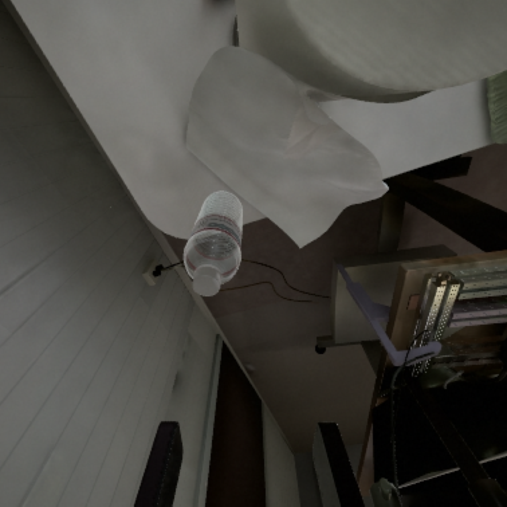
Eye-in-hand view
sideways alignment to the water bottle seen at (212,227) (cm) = 3.5 to the left
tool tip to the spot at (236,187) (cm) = 32.2
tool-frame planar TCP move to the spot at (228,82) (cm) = 1.0 to the left, then 14.5 up
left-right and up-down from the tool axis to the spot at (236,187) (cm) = 1.2 to the left, then 6.8 up
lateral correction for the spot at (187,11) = left
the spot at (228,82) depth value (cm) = 13.4
